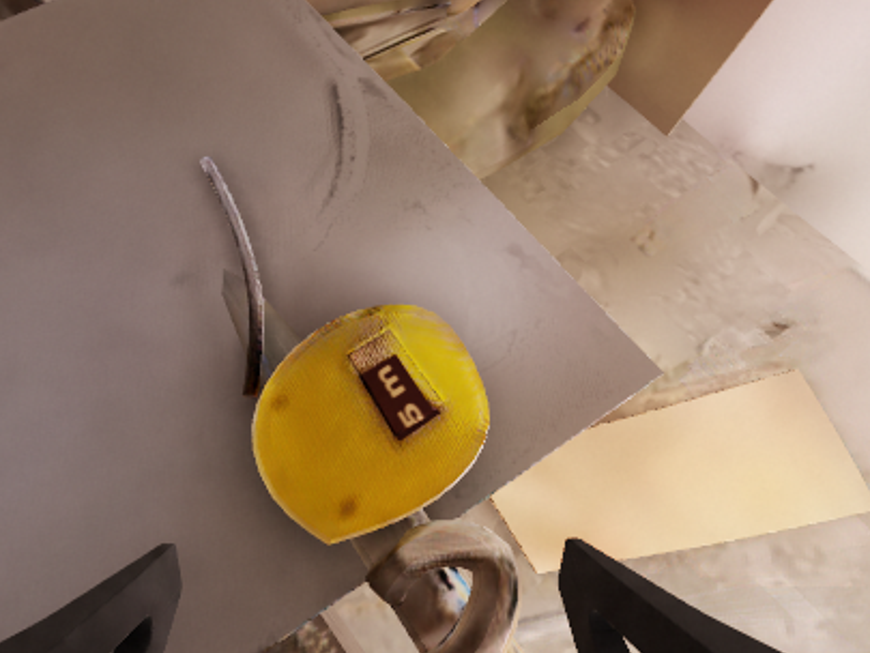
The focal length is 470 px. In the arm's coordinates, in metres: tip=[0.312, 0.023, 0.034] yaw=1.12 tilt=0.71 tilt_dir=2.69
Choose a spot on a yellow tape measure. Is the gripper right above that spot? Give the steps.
Yellow tape measure: pixel (398, 434)
Going straight down, the gripper lands at: (367, 550)
Offset right in the image ≈ 0.009 m
Offset up in the image ≈ 0.036 m
Image right, in the arm's axes = (cos(yaw), sin(yaw)) = (cos(1.12), sin(1.12)) = (0.436, 0.900)
Image up, in the arm's axes = (-sin(yaw), cos(yaw)) = (-0.900, 0.436)
Move = offset right * image right + offset up * image up = 0.009 * (0.436, 0.900) + 0.036 * (-0.900, 0.436) = (-0.028, 0.024) m
Goal = tip + move = (0.312, 0.023) + (-0.028, 0.024) = (0.284, 0.047) m
Length of the move = sqrt((-0.028)^2 + 0.024^2) = 0.037 m
Lined up (within 0.02 m)? 0.037 >= 0.02, so no
